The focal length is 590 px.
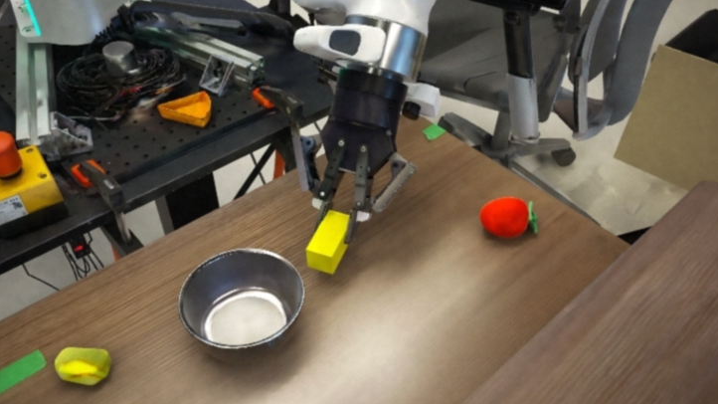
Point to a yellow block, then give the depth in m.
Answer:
(329, 240), 0.614 m

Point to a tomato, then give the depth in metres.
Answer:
(506, 221), 0.670 metres

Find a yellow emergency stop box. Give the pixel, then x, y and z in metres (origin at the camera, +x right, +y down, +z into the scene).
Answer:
(32, 192), at (-0.360, -0.010, 0.657)

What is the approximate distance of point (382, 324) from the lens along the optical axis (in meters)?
0.600

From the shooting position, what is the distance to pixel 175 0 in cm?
111.8

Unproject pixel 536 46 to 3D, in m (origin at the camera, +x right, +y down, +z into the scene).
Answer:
(0.434, -0.381, 1.446)

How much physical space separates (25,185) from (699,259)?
680 millimetres

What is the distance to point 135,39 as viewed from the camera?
0.962m

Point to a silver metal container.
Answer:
[268, 289]

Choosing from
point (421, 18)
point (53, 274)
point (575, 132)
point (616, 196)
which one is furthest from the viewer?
point (616, 196)

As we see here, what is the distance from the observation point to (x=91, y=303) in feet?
2.002

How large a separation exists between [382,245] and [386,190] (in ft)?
0.312

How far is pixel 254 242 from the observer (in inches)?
26.71

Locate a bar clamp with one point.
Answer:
[119,243]

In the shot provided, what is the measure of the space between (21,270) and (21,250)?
1014 millimetres

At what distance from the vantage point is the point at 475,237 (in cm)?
69.4

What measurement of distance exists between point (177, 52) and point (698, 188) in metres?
0.738

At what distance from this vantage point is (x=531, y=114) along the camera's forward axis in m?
1.224

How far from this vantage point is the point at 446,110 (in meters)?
2.122

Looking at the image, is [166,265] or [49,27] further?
[49,27]

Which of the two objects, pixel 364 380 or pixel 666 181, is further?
pixel 666 181

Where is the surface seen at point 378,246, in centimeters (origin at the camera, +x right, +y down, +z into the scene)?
(2.2, 5.1, 67.9)
